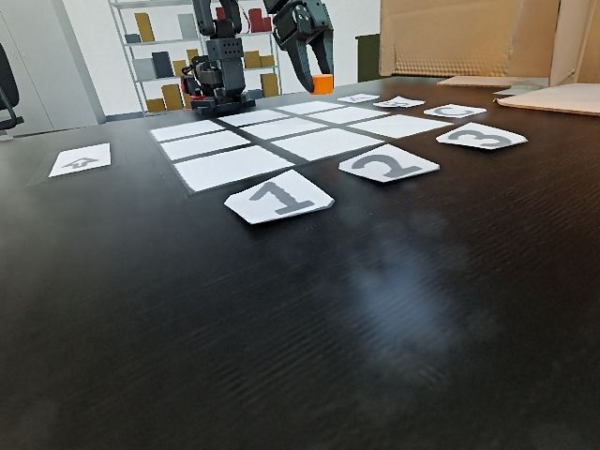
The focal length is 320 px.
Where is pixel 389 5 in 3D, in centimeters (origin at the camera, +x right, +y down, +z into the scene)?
(20.1, -49.3, 71.2)

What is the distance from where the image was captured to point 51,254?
0.175 m

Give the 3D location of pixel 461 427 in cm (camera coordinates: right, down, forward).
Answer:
(4.2, 5.2, 8.2)

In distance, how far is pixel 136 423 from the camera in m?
0.089

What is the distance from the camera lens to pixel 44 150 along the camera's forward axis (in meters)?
0.406

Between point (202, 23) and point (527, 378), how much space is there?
0.554 meters

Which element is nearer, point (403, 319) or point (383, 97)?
point (403, 319)

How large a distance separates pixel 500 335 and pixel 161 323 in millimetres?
121

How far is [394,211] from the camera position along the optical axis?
18.6cm

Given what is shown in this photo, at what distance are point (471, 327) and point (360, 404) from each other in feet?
0.159

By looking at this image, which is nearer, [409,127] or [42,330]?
[42,330]

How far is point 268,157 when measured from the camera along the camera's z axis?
0.297 m

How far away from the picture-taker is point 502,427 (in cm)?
8.1

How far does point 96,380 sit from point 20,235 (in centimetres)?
15.2

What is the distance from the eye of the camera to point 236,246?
6.57 inches

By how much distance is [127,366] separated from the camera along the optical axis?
4.20 inches

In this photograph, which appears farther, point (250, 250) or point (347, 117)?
point (347, 117)
